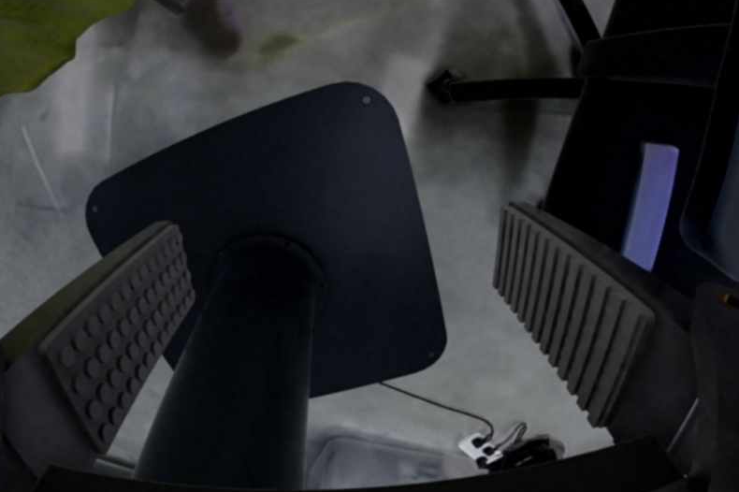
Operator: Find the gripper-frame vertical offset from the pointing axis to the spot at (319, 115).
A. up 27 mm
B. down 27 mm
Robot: A. up 27 mm
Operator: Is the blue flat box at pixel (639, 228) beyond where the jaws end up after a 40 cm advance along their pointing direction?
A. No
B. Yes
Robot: A. No
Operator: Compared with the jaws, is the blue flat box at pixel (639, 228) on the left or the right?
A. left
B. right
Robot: B. right
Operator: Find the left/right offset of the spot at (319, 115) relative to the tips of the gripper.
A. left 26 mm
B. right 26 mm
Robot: A. left 26 mm
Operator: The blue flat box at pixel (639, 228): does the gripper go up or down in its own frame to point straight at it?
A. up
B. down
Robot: B. down
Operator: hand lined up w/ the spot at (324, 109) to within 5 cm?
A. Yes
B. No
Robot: A. Yes
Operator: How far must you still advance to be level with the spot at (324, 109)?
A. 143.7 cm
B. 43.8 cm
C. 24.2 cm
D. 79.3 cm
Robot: B. 43.8 cm
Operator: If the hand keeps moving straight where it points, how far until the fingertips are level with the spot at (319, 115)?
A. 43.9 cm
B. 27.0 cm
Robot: A. 43.9 cm
